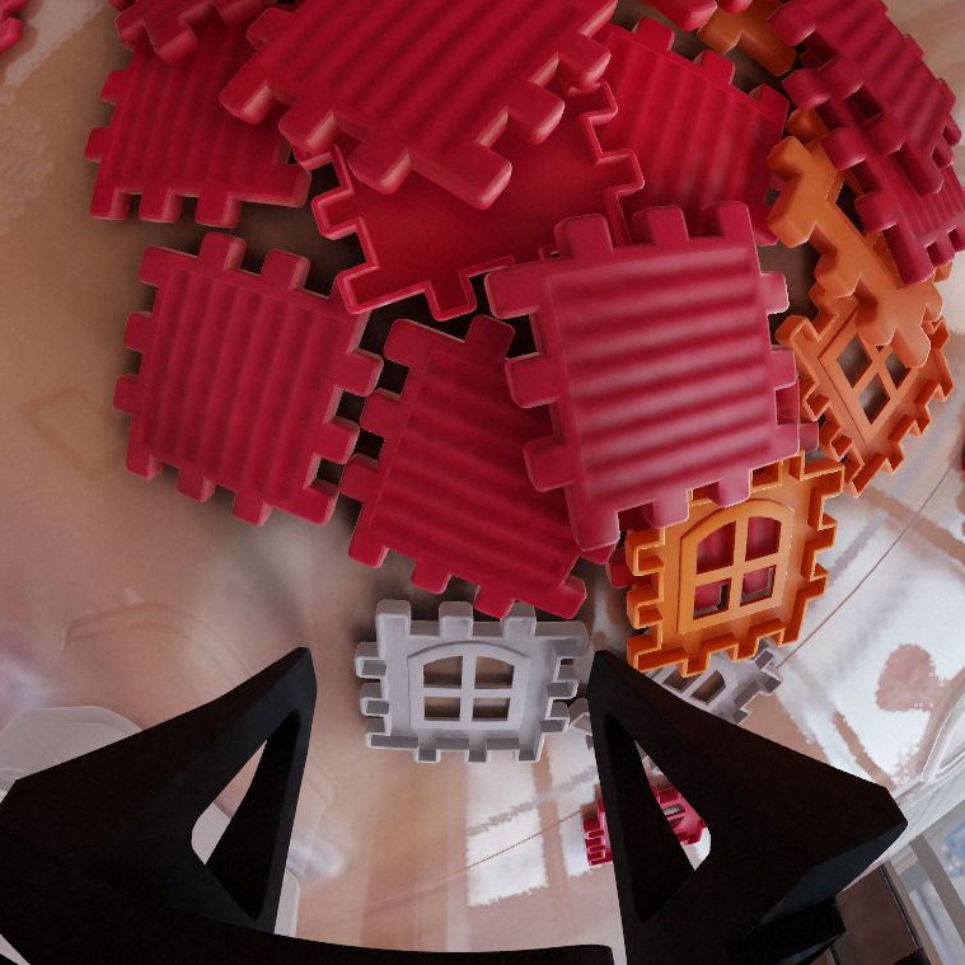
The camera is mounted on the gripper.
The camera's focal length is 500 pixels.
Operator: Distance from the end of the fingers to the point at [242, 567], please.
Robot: 55 mm
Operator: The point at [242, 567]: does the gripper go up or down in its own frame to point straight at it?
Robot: up
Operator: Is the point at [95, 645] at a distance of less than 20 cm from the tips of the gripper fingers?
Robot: yes
